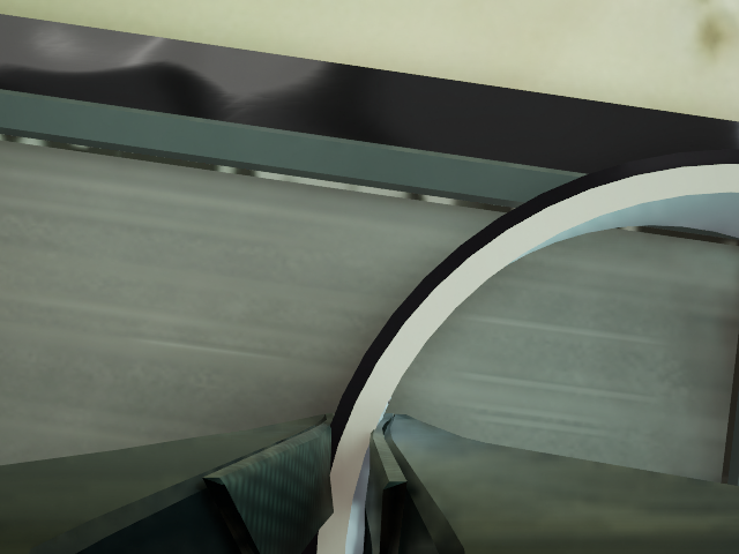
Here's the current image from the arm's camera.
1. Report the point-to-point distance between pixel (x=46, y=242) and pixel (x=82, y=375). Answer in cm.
1.9 centimetres
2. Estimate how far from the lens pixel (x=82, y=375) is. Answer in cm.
11.5 centimetres
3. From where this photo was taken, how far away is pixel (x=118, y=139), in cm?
11.4 centimetres
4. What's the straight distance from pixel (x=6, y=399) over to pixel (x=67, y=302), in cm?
1.5 centimetres
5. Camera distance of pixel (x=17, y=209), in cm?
11.6 centimetres
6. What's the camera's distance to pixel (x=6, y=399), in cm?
11.5 centimetres
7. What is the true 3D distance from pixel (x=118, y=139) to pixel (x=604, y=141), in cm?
6.8 centimetres
